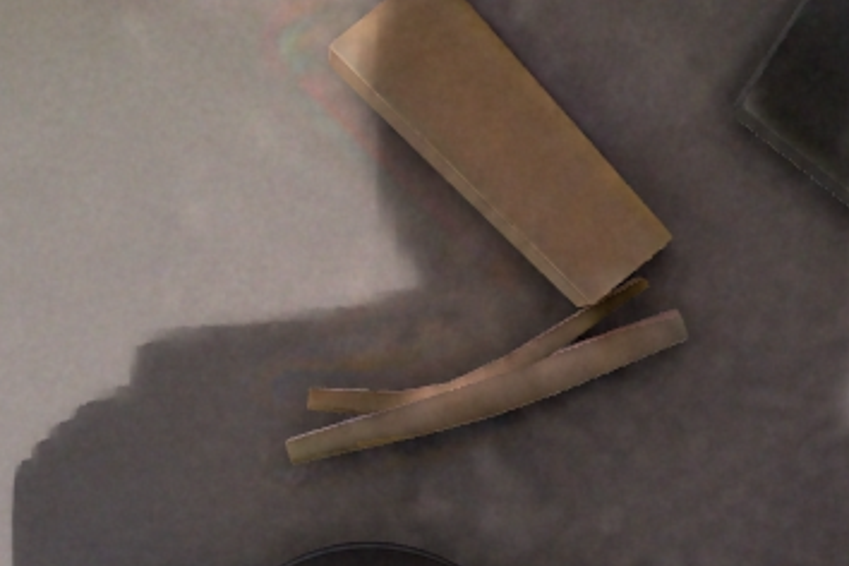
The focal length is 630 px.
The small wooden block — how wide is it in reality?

Approximately 2.8 centimetres.

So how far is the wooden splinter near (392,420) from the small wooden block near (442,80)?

Approximately 7.6 centimetres.

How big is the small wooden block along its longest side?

Approximately 8.1 centimetres.

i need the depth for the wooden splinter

Approximately 14.7 centimetres.

